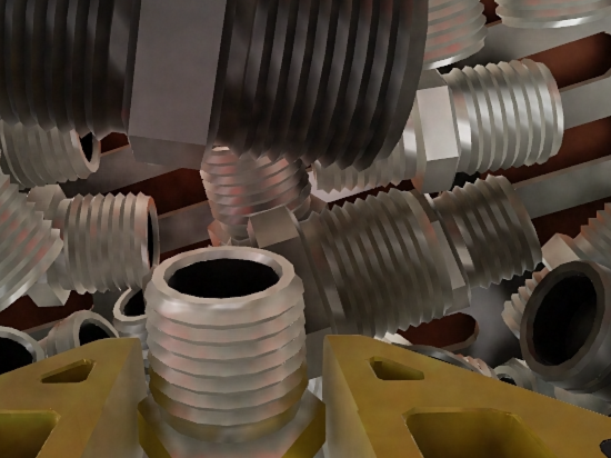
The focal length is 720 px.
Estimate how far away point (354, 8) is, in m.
0.067
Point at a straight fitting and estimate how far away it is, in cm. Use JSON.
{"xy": [96, 55], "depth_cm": 6.7}
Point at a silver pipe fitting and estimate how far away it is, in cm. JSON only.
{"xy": [232, 326], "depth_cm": 7.9}
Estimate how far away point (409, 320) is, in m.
0.110
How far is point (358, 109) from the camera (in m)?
0.069
